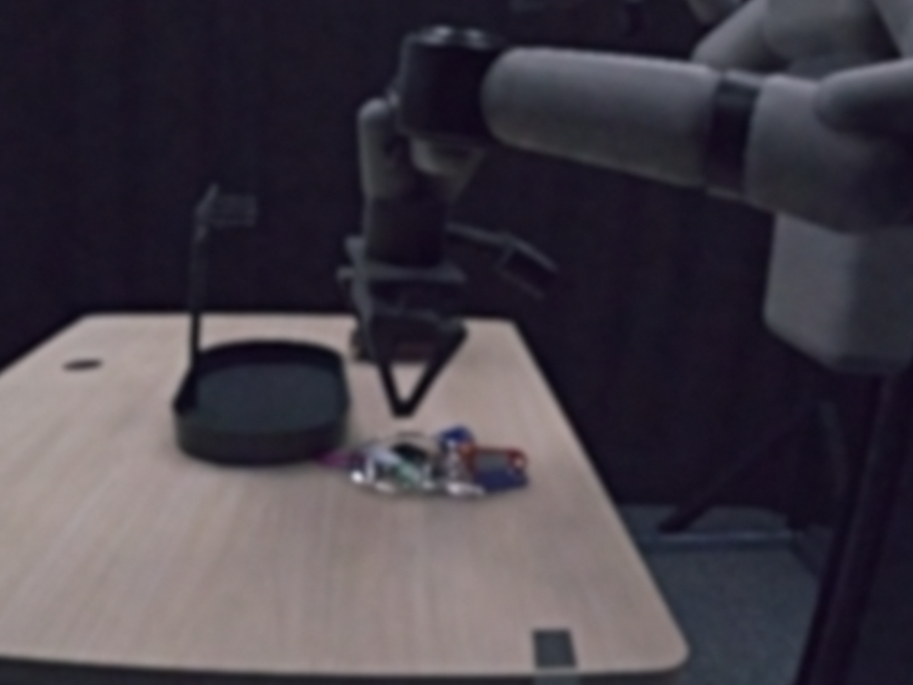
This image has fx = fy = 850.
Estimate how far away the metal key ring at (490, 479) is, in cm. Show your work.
Real size ≈ 13.3 cm
Opposite edges: (352, 452), (525, 468)
Apparent size = sqrt((525 - 352)^2 + (468 - 452)^2) = 174 px
Depth = focal length * real size / apparent size = 850 * 13.3 / 174 = 65.0 cm
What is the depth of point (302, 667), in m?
0.401
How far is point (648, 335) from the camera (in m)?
2.161
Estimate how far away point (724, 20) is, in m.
0.970
